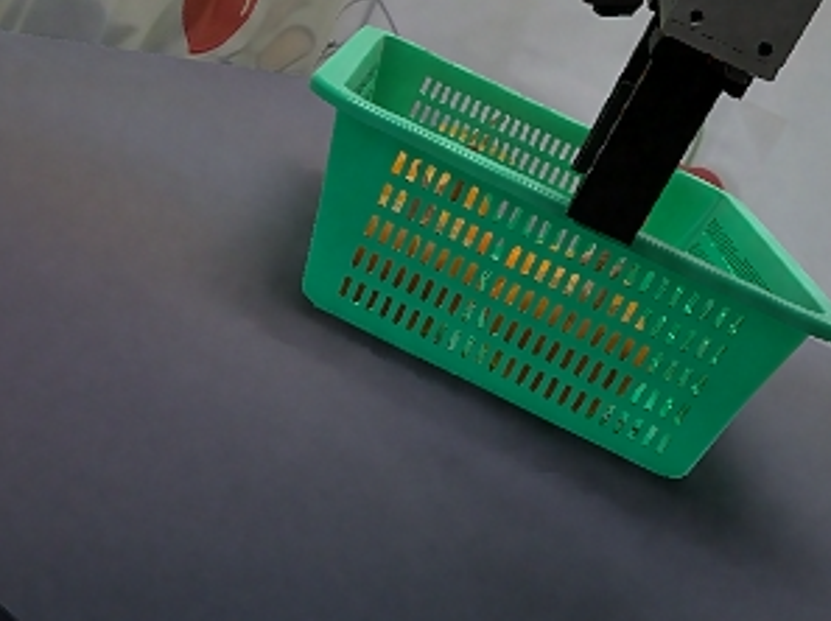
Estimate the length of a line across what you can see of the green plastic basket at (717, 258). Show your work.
Real size ~ 21.8 cm
Edges: (327, 154), (775, 373)
Apparent size = sqrt((775 - 327)**2 + (373 - 154)**2) = 499 px
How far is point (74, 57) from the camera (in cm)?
101.0
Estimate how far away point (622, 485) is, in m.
0.662
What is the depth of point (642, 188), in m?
0.605
